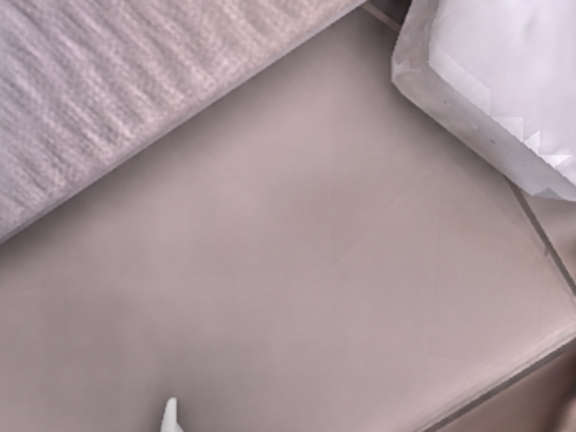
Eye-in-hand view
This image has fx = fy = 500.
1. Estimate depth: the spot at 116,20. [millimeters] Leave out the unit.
76
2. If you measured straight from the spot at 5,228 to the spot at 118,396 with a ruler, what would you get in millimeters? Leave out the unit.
44
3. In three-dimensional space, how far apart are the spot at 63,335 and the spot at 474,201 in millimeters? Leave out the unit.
86
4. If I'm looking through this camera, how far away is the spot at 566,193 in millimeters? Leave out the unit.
100
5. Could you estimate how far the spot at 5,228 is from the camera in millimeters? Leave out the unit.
77
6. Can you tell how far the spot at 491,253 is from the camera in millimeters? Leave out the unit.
108
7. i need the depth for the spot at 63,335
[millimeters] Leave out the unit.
93
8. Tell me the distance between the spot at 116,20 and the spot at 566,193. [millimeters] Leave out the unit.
83
